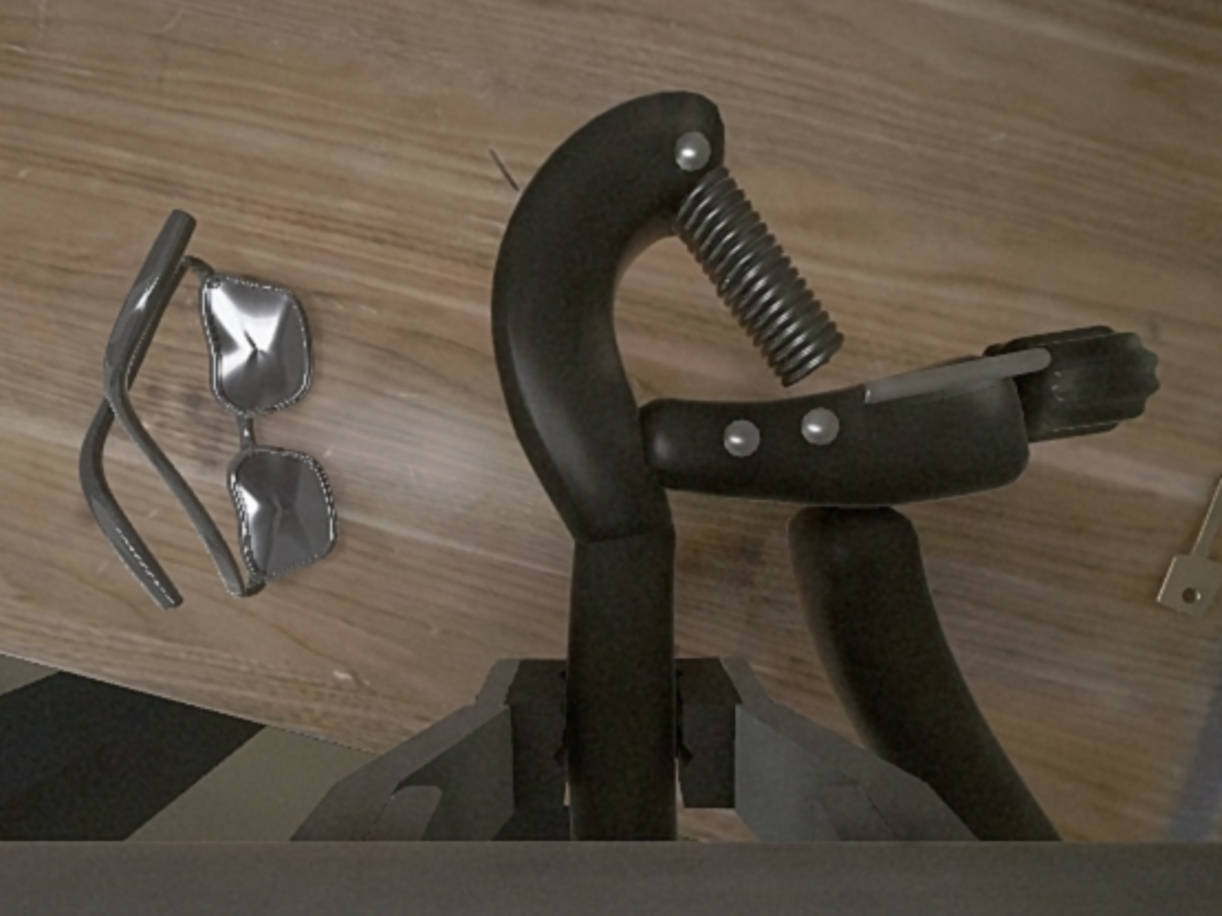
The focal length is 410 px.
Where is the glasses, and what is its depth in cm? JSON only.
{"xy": [265, 349], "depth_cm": 18.6}
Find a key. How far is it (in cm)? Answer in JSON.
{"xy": [1179, 569], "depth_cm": 18.4}
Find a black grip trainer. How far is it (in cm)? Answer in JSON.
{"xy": [571, 375], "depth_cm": 6.4}
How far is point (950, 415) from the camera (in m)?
0.064
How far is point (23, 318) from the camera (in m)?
0.192
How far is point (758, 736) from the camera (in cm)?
6.1
